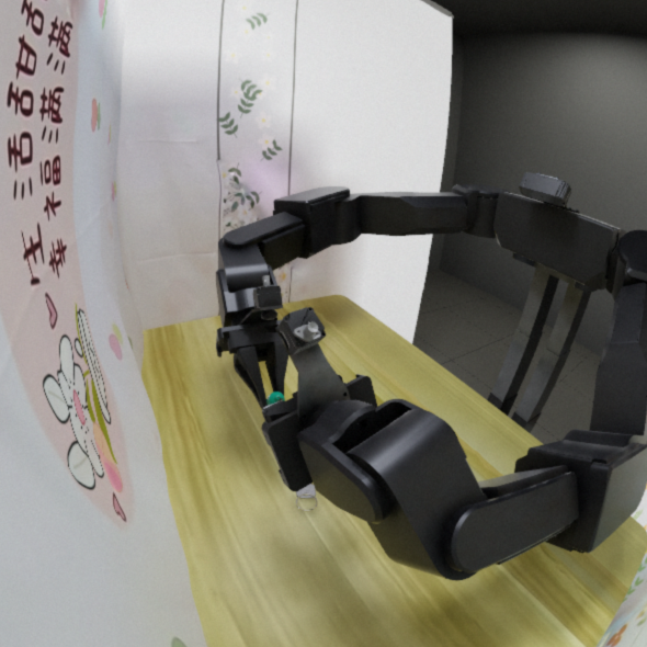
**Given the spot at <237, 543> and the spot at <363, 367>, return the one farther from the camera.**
the spot at <363, 367>

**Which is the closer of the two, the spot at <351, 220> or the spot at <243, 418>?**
the spot at <243, 418>

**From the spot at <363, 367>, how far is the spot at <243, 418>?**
27.0 cm

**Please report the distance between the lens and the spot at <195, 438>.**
47.7 cm

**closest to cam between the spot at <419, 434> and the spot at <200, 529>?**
the spot at <419, 434>

